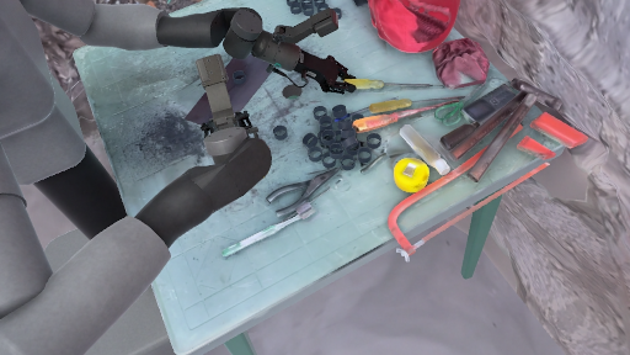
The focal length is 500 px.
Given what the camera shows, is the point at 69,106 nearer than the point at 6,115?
No

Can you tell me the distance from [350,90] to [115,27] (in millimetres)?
501

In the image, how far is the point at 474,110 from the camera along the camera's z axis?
3.421 feet

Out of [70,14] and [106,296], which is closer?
[106,296]

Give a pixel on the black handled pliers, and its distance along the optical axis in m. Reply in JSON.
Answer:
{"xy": [304, 197], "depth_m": 0.963}

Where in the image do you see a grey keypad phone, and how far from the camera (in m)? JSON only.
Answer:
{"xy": [476, 107], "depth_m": 1.046}

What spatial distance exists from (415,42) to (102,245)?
814mm

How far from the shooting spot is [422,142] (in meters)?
0.989

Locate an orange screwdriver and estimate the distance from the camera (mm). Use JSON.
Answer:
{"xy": [362, 122], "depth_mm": 1015}

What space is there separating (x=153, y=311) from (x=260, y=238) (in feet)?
2.050

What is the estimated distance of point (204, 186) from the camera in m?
0.642

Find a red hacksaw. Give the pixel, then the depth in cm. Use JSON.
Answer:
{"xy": [394, 228], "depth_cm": 91.2}

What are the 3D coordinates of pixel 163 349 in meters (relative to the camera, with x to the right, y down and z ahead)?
(-0.412, 0.465, 1.358)

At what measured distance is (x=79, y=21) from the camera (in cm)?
100.5

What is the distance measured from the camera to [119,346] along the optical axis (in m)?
1.333

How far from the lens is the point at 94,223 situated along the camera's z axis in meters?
1.125

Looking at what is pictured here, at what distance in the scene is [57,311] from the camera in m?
0.510

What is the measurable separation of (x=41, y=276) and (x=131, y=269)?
9.0 centimetres

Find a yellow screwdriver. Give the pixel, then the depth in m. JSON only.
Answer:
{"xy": [372, 84], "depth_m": 1.096}

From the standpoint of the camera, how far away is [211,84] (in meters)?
0.777

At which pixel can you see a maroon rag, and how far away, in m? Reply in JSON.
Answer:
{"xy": [473, 63], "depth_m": 1.083}

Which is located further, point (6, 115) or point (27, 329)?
point (6, 115)

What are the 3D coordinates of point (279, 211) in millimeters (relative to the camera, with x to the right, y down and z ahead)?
(-66, 64, 949)
